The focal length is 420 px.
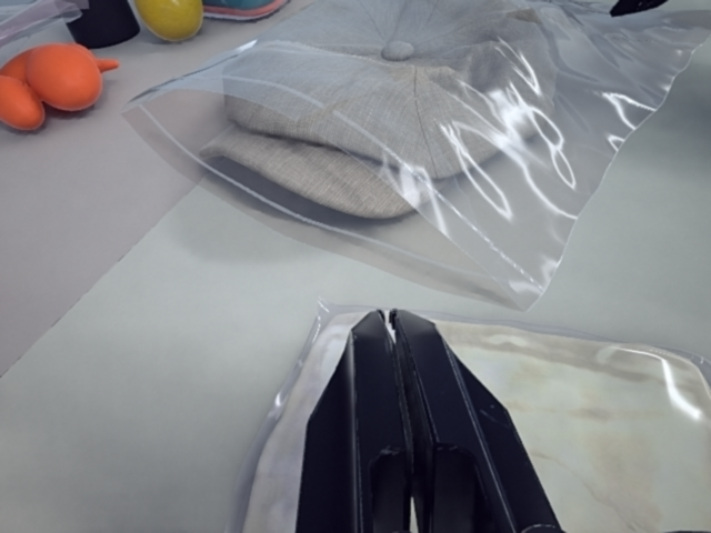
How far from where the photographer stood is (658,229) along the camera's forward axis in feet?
0.661

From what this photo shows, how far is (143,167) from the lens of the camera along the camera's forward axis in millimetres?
284

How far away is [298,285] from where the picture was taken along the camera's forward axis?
200 millimetres

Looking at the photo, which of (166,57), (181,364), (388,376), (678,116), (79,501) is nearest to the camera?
(388,376)

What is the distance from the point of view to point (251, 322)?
18.8 centimetres

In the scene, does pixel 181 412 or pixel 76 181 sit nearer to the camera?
pixel 181 412

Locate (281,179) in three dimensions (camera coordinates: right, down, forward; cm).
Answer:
(-3.5, -4.2, 20.1)

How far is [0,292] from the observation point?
8.55 inches

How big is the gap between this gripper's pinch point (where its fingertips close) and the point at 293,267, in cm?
10.9

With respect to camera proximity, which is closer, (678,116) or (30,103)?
(678,116)

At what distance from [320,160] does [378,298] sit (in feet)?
0.244

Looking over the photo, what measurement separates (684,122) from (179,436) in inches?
12.72

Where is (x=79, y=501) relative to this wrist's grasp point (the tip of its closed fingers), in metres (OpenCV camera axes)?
(-0.103, 0.068, 0.037)

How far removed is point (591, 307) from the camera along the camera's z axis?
17.6cm

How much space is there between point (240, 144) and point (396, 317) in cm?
15.3

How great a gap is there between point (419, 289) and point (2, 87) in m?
0.349

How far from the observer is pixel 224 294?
0.660 ft

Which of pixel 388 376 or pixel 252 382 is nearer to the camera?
pixel 388 376

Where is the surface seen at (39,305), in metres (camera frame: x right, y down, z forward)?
(-0.157, 0.020, 0.208)

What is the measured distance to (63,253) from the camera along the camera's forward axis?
233 millimetres

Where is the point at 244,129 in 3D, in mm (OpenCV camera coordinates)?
(-61, -75, 231)

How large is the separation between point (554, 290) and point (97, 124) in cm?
35.0

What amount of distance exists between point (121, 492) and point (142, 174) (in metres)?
0.201

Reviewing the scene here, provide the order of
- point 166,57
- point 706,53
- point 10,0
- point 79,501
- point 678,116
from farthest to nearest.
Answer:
point 10,0
point 166,57
point 706,53
point 678,116
point 79,501

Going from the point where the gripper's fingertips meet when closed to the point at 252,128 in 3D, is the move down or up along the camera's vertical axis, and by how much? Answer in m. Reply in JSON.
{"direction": "up", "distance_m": 0.085}

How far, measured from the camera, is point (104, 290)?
0.692ft

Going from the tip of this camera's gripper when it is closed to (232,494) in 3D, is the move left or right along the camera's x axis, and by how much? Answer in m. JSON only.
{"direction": "left", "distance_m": 0.049}
